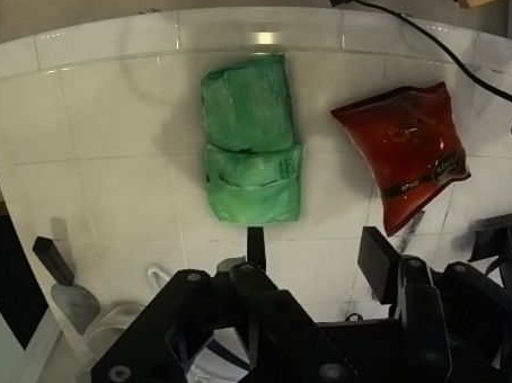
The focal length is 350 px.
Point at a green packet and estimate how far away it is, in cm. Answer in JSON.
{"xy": [268, 156], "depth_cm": 33.6}
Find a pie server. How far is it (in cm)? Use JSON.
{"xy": [84, 311], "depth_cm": 47.7}
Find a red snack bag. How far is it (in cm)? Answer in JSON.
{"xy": [414, 154], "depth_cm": 27.4}
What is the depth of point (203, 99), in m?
0.30
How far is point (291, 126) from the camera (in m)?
0.33
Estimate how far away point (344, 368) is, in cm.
6.9
